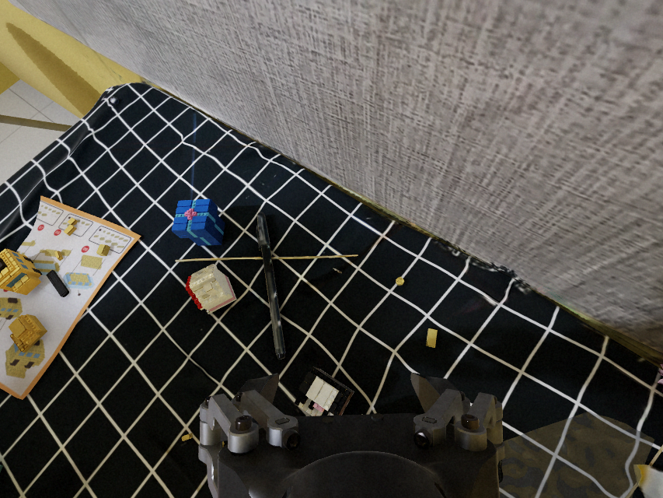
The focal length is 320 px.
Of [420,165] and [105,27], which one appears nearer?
[420,165]

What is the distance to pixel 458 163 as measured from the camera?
22.6 centimetres

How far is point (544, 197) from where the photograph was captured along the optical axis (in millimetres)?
203

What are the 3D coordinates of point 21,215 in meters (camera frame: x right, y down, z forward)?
(-0.385, -0.041, 0.394)

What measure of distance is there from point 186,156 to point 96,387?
0.277 meters

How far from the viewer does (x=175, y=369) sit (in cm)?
30.5

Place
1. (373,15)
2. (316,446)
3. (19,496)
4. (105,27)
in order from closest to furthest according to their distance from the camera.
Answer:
(316,446)
(373,15)
(19,496)
(105,27)

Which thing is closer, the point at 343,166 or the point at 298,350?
the point at 298,350

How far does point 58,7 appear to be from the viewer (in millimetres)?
499

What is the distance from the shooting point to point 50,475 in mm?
280

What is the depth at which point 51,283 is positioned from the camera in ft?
1.174

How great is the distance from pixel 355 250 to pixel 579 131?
208 millimetres

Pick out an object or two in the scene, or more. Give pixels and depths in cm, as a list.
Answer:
- paper instruction manual [10,373]: 32.0 cm
- pen [266,250]: 32.9 cm
- yellow toy brick minibus [4,266]: 33.6 cm
- white toy brick model [218,288]: 29.4 cm

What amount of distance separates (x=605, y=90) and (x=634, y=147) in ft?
0.108

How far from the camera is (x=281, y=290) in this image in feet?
1.061

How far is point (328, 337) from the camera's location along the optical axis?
299 millimetres

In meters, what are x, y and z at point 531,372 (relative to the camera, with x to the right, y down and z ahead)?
(0.168, 0.104, 0.268)

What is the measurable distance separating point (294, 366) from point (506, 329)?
7.63 inches
